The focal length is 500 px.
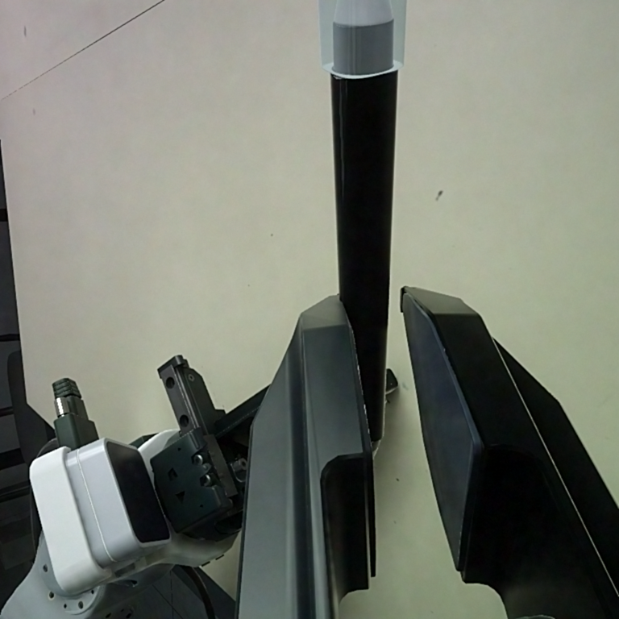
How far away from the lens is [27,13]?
0.512 metres

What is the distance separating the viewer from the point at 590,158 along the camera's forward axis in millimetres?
156

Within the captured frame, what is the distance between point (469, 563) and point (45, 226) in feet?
1.940

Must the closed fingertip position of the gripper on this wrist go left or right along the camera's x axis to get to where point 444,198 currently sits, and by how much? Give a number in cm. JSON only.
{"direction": "right", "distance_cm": 4.1}

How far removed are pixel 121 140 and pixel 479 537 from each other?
40.2 centimetres

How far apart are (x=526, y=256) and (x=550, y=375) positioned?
4.2cm

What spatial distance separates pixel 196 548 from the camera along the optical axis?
0.757 ft

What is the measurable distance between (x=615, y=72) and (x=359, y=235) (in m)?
0.118

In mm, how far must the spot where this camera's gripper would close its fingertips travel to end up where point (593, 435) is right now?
109

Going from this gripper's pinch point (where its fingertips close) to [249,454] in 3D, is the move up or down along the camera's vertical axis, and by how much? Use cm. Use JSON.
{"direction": "down", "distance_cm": 2.1}

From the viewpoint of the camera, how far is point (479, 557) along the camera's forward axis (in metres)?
0.066

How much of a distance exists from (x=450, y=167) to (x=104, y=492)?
6.75 inches

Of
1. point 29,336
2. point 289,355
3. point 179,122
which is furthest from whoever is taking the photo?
point 29,336

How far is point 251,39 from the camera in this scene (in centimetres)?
26.5

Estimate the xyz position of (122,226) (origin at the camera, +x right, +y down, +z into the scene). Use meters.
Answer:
(-0.153, -0.067, 0.410)

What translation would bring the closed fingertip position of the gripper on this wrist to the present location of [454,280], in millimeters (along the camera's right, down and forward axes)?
(45, -9, 88)

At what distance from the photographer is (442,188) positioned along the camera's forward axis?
0.194 meters

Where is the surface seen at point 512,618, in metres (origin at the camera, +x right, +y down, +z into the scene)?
(0.026, 0.039, 0.064)

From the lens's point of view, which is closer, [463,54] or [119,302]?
[463,54]

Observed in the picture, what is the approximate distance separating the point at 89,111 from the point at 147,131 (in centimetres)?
10.9

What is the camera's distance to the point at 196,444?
0.711 ft

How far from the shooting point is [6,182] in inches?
25.56

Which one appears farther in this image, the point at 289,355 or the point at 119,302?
the point at 119,302

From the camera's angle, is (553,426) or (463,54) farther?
(463,54)

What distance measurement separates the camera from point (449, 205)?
193mm

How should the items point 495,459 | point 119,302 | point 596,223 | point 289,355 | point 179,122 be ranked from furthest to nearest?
point 119,302, point 179,122, point 596,223, point 289,355, point 495,459

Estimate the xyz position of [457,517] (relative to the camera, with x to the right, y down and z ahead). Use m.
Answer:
(0.020, 0.027, 0.067)
